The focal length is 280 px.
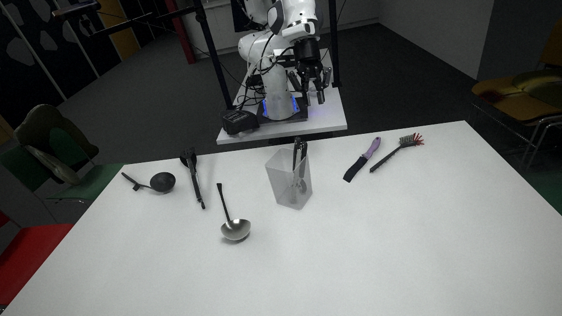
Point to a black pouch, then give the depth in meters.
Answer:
(236, 125), 1.243 meters

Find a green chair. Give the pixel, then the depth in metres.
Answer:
[60,139], 1.776 metres

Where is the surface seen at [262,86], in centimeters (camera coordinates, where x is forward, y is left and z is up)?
(169.0, 11.4, 43.2)

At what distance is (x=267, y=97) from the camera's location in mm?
1309

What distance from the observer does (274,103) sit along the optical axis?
1.30 metres

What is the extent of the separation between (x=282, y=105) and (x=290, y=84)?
0.46 meters

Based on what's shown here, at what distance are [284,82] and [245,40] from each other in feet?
0.80

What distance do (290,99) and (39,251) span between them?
143.3 centimetres

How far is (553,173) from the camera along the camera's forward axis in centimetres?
117.3

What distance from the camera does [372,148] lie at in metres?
1.04

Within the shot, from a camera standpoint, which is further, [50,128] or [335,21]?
[50,128]

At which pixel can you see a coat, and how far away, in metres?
[39, 129], 1.687 metres

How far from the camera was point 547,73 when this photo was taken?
1.54m

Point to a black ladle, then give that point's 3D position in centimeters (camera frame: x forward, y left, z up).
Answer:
(167, 181), at (104.6, 42.6, -8.7)

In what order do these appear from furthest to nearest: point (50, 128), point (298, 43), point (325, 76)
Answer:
point (50, 128), point (325, 76), point (298, 43)

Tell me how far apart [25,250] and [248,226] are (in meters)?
1.36

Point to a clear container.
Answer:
[294,196]

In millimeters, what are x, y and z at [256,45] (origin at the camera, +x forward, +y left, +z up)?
(1141, 102, 460)

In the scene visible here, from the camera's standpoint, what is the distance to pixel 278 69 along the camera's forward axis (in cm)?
122.3

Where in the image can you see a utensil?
(404, 139)

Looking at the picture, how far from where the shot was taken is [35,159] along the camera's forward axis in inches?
66.53

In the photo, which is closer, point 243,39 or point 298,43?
point 298,43

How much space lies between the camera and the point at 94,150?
6.688 ft
